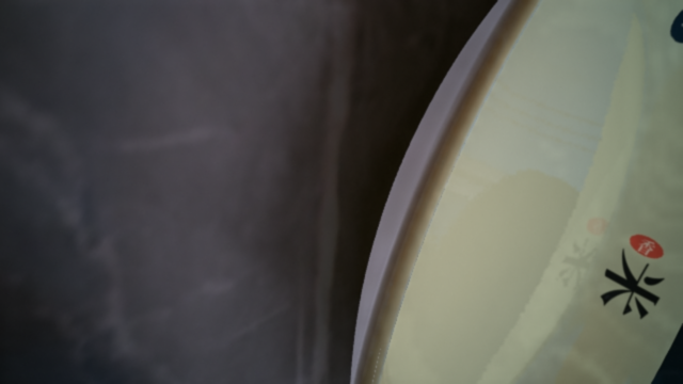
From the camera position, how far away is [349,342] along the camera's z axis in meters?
0.13

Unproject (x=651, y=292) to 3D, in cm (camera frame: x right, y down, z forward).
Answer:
(7.6, 2.5, 20.1)

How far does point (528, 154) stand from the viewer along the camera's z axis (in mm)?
145

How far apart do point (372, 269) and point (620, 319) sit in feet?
0.38

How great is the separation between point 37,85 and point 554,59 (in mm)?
92

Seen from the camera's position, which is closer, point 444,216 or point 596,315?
point 444,216

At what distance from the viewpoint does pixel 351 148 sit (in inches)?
4.50

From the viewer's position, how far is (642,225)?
0.20 meters

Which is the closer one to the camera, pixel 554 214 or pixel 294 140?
pixel 294 140

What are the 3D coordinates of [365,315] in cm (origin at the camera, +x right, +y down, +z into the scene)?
(0.3, 1.5, 10.0)

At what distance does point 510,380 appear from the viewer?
18.0cm

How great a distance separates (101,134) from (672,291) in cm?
16.4

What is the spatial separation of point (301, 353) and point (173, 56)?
0.184ft

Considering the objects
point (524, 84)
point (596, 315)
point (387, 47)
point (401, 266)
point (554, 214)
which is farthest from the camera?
point (596, 315)

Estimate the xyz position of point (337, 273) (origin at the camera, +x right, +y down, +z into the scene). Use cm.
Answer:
(-0.1, 1.2, 12.3)

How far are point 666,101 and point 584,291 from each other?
1.88 inches

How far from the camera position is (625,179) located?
0.622ft

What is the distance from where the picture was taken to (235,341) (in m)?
0.11

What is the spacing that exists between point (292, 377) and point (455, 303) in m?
0.04

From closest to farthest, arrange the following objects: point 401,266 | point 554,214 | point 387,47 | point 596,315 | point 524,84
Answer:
point 401,266, point 387,47, point 524,84, point 554,214, point 596,315

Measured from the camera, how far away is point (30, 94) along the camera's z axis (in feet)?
0.24

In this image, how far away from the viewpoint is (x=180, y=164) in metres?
0.09

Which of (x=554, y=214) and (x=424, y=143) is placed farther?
(x=554, y=214)
